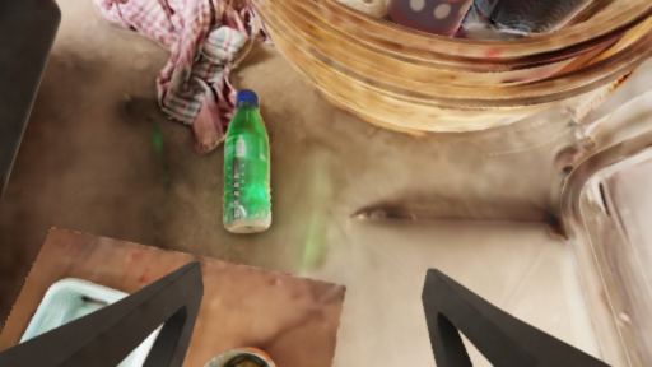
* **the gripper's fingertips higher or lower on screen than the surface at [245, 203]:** lower
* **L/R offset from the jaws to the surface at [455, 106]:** 13.8 cm right
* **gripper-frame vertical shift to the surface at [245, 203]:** 8.5 cm down
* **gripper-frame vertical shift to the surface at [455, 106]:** 1.3 cm up
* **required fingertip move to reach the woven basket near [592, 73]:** 27.2 cm right, 4.4 cm up, 24.1 cm forward
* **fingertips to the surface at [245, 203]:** 24.4 cm
